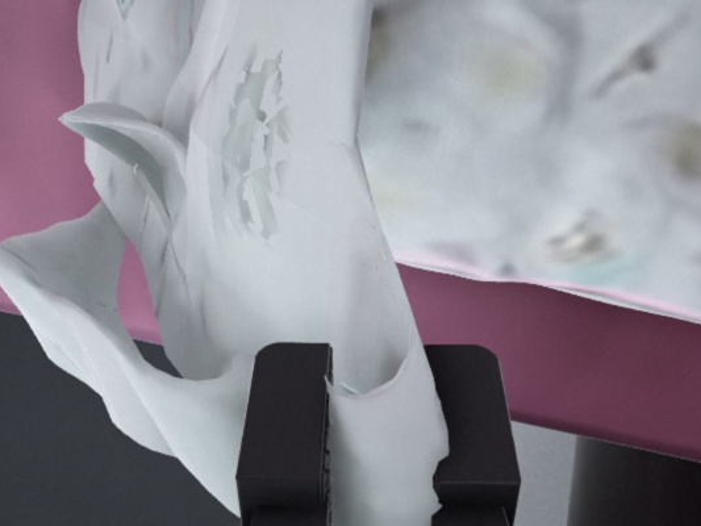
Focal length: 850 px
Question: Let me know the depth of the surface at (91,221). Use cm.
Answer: 24.6cm

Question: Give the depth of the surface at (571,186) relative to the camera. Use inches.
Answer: 9.8in

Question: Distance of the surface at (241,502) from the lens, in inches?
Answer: 3.0in

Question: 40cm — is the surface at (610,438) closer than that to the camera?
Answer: Yes

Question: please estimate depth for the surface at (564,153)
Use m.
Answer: 0.247m

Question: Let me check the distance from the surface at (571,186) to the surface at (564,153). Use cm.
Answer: 1.0cm

